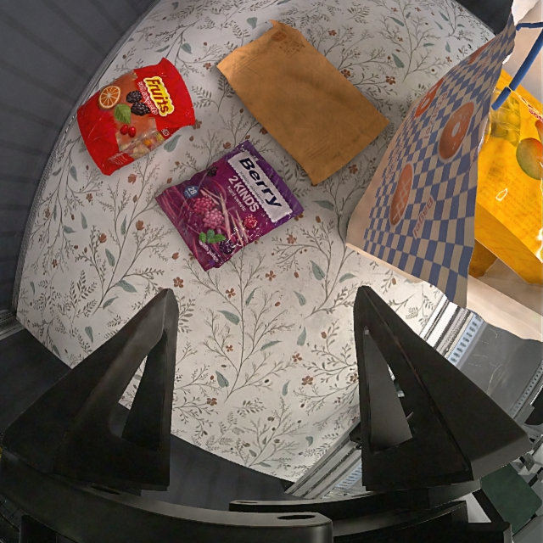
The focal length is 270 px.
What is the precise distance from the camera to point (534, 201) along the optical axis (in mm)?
113

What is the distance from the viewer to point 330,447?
0.424 m

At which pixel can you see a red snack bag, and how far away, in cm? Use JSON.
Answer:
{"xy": [119, 105], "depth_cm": 28.0}

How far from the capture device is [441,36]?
0.984 feet

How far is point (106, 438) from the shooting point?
4.8 centimetres

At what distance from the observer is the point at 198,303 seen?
38.4 centimetres

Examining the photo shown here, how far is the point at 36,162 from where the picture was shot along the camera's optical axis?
341 mm

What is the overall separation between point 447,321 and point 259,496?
50.0 centimetres

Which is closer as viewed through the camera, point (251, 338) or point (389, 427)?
point (389, 427)

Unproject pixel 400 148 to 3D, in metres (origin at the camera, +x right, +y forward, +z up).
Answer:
(0.127, 0.223, 0.121)

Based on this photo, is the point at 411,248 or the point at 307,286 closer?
the point at 411,248

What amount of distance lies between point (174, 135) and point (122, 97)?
101 millimetres

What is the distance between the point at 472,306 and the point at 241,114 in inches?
14.53

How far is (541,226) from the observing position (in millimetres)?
113

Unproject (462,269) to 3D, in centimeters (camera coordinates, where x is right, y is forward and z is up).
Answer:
(8.1, 9.4, 0.1)

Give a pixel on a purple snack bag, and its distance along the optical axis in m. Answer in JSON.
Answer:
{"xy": [213, 201], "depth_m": 0.333}

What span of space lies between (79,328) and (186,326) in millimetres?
221

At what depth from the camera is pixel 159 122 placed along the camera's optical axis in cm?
30.3

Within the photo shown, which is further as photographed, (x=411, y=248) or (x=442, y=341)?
(x=442, y=341)
